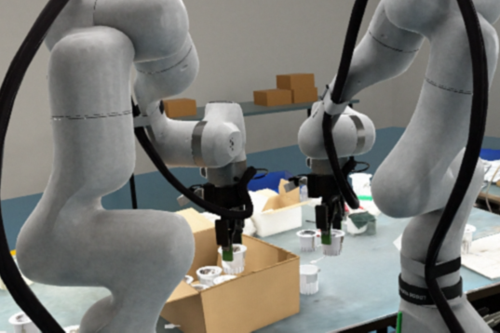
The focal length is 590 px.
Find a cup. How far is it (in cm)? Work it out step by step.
Location: (363, 228)
Opposite edges: (347, 223), (376, 223)
Size in pixels = 376 − 347 = 29 px
True size ≈ 9.2 cm
Distance from the camera = focal length × true size / size in pixels = 590 × 9.2 / 29 = 187.2 cm
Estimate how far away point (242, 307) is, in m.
1.27
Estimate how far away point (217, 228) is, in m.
1.27
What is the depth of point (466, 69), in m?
0.96
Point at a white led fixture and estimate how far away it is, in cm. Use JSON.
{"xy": [334, 248], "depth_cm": 145.0}
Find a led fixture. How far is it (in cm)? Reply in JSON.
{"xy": [239, 251], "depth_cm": 132.7}
